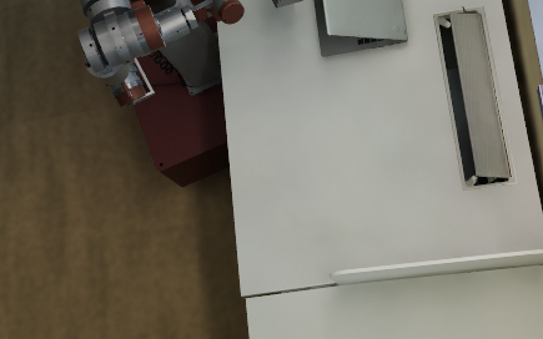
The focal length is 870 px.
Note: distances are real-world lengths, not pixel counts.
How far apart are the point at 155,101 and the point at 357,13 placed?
937 mm

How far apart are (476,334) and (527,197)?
0.383 metres

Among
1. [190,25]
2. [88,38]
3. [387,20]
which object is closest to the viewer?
[88,38]

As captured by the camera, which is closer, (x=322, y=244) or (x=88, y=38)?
(x=88, y=38)

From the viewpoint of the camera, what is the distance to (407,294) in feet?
7.430

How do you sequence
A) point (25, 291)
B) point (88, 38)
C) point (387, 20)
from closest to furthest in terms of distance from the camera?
1. point (88, 38)
2. point (387, 20)
3. point (25, 291)

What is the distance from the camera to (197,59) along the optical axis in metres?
2.798

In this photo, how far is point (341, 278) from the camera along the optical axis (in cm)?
218.5

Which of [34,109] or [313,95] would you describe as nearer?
[313,95]

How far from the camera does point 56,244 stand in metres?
3.317

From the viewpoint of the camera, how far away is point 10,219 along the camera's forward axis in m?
3.380

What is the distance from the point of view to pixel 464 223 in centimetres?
227.6

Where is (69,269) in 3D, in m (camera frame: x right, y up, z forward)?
(-0.750, -0.374, 3.284)

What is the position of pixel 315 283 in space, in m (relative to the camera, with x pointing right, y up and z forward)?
(0.116, -0.305, 2.323)

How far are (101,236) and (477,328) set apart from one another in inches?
62.67

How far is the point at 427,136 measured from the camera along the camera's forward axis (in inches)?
92.57

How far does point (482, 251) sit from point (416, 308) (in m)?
0.229

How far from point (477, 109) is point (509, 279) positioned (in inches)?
18.08

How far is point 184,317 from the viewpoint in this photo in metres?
3.150

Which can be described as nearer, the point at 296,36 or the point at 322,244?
the point at 322,244

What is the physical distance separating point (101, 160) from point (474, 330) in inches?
66.86

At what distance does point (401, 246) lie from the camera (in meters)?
2.298

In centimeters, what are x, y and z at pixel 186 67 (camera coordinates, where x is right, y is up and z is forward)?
(-27.1, 32.6, 282.6)
